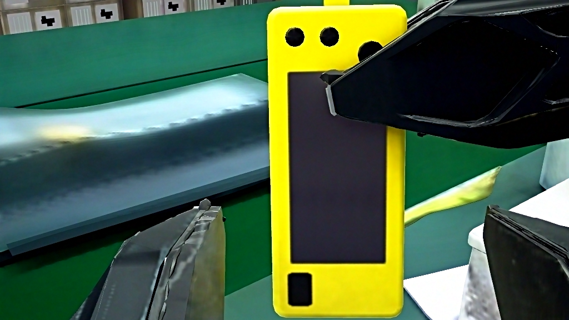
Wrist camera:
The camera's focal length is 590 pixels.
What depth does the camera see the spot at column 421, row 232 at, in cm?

40.2cm

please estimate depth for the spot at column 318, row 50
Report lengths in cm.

10.9cm

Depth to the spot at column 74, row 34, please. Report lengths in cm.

97.5cm

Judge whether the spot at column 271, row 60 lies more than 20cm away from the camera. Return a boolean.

false

